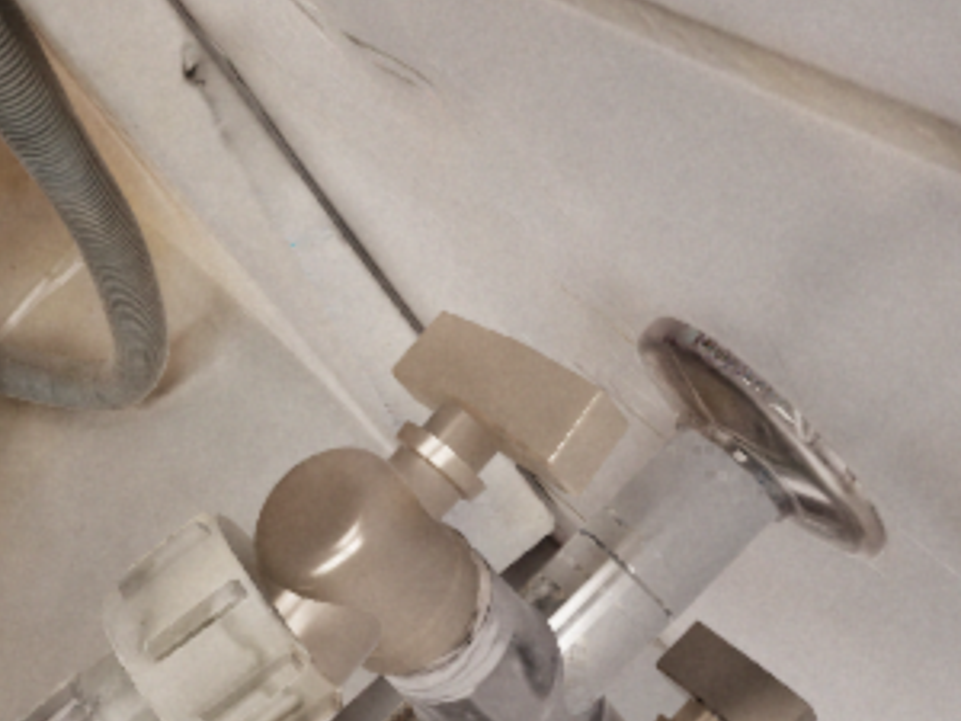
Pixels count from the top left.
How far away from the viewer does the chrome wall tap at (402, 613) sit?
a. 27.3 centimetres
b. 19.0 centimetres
b.
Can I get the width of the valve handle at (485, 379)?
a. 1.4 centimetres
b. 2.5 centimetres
a.
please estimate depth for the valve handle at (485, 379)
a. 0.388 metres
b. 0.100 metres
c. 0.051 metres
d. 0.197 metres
d.
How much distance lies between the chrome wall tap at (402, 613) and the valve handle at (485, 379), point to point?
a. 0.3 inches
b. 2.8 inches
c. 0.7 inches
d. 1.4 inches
d.
